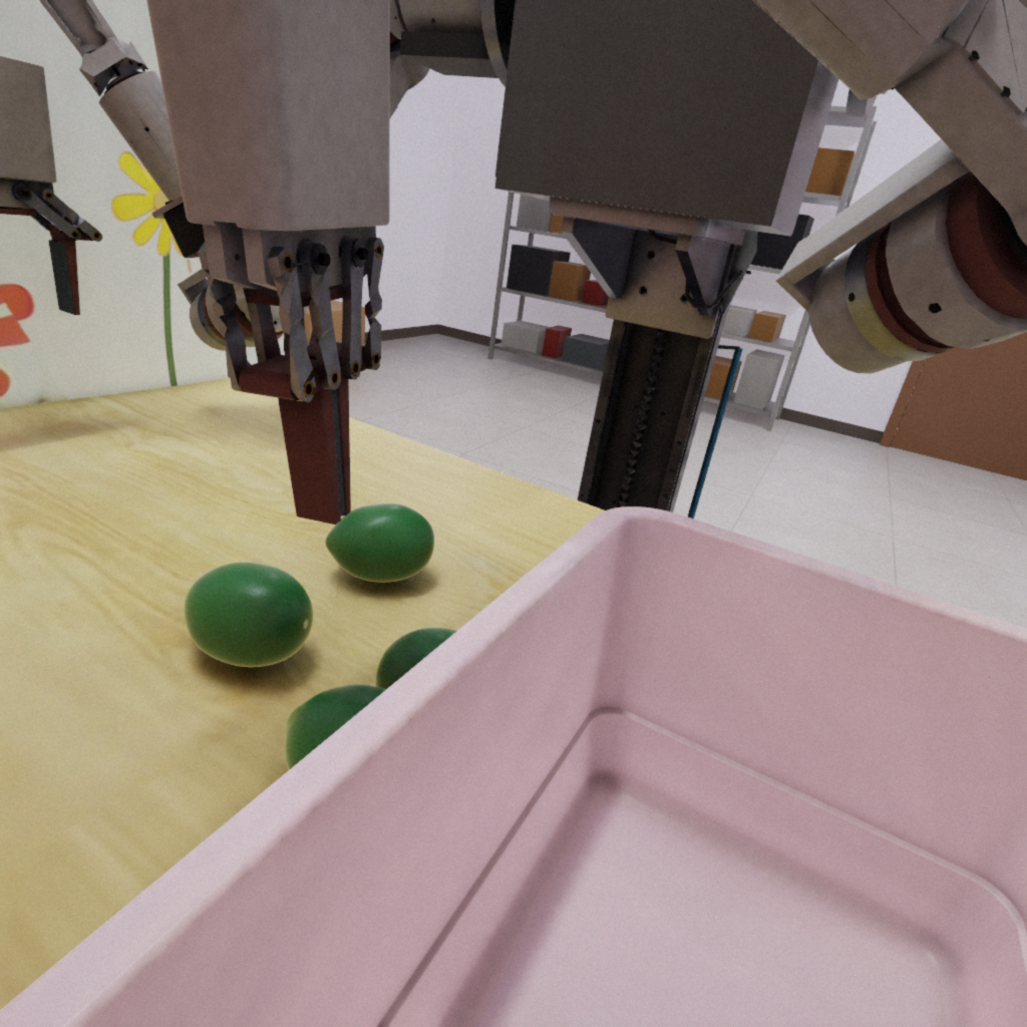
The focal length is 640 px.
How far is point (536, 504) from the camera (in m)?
0.625
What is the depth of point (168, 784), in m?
0.285
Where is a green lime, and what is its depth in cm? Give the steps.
Pixel: (274, 623)
Endpoints: (184, 614), (312, 614)
Apparent size = 312 − 184 = 128 px
Real size ≈ 6.6 cm
Distance from the camera = focal length × real size / apparent size = 640 × 6.6 / 128 = 33.0 cm
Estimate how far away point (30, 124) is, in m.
0.493
